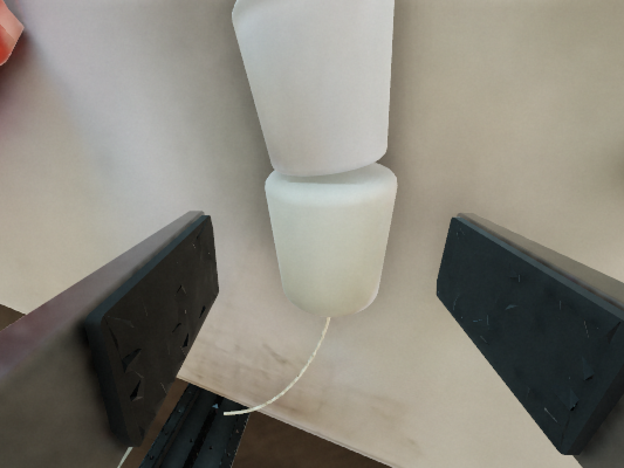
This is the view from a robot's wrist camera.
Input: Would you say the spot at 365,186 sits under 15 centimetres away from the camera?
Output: yep
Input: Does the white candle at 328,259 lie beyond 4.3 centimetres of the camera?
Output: yep
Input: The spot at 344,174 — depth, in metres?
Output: roughly 0.076 metres
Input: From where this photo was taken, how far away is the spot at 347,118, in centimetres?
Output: roughly 6.4 centimetres
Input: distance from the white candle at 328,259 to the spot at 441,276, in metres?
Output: roughly 0.032 metres
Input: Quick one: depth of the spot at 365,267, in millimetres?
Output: roughly 81 millimetres
